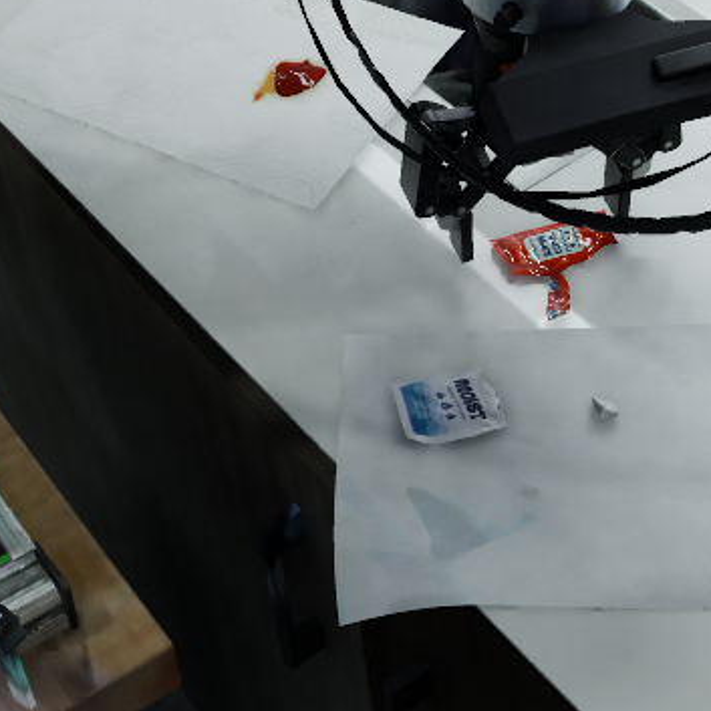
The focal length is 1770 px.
The distance from the camera to the red sachet near (532, 254) is 1007 millimeters.
Point (587, 522) lies at a distance from point (641, 367) of about 106 millimeters.
The distance from the camera to the blue white wipe sachet near (430, 411) is 937 millimeters.
Looking through the camera, the paper sheet near (569, 482) is about 907 millimeters away.
